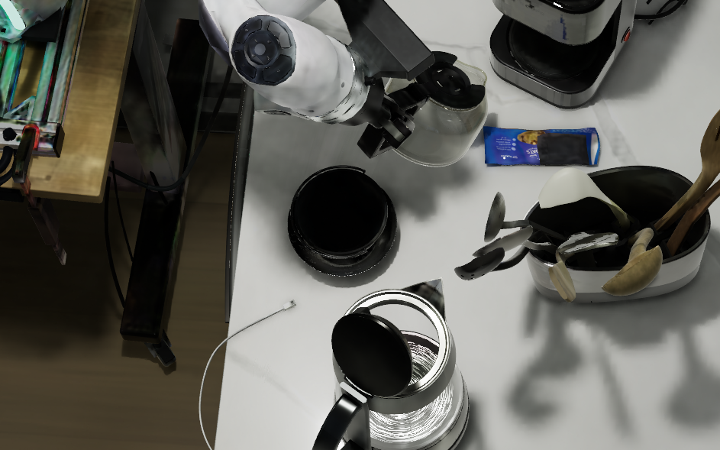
Q1. distance camera the metal utensil at (580, 245)
In m, please. Just the number.
A1. 1.95

Q2. distance camera the white rice paddle at (563, 188)
In m, please. Just the number.
A2. 1.96

Q3. camera to the blue wrapped snack bar at (531, 147) distance pls
In m, please. Just the number.
A3. 2.18

Q4. Is the separation between the silver ladle at (492, 221) and the camera under 0.8 m? Yes or no?
A4. No

